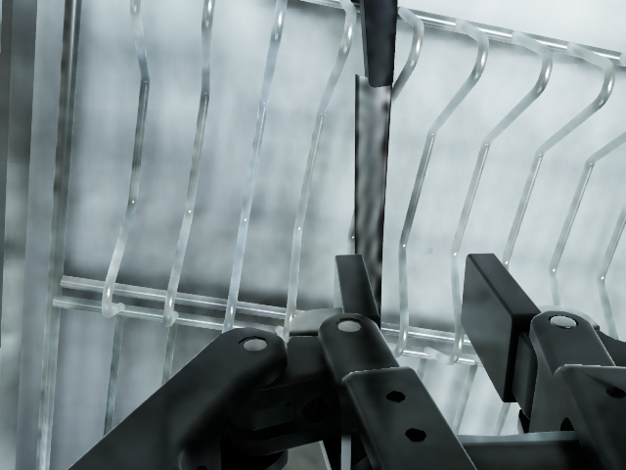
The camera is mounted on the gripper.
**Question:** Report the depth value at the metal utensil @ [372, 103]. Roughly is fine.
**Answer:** 24 cm

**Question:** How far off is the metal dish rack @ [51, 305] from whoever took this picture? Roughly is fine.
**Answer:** 28 cm

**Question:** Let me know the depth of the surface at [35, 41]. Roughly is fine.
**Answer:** 27 cm

